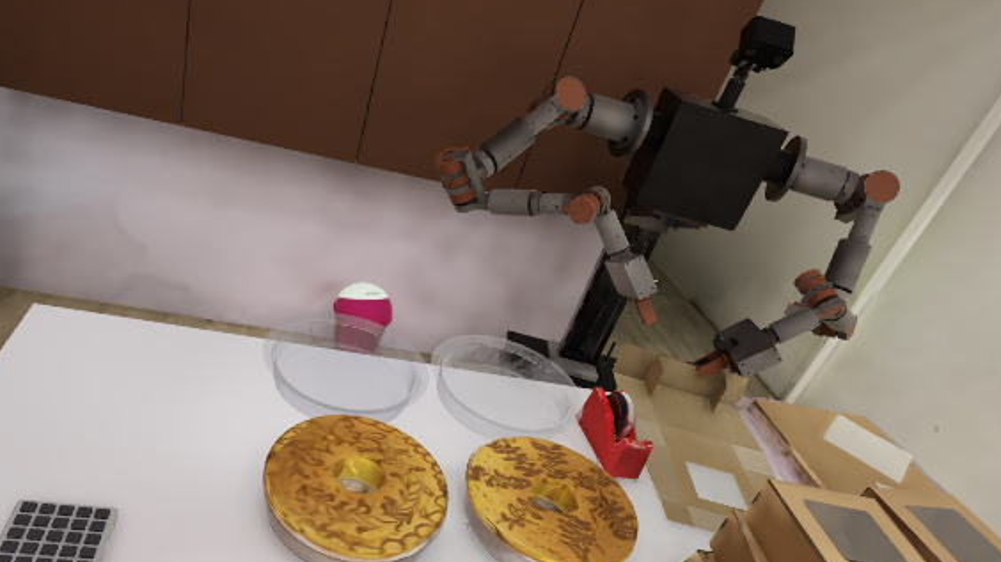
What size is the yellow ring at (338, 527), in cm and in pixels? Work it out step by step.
Physical span ≈ 26.3 cm
Opposite edges: (264, 464), (446, 509)
Span in pixels = sqrt((446 - 264)^2 + (509 - 464)^2) = 187 px
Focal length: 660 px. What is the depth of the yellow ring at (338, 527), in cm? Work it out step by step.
Depth = focal length * physical span / span in pixels = 660 * 26.3 / 187 = 92.8 cm
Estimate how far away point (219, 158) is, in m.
2.355
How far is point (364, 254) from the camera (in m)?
2.622
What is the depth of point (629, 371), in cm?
152.1
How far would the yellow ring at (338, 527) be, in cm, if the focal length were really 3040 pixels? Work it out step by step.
Depth = focal length * physical span / span in pixels = 3040 * 26.3 / 187 = 427.6 cm
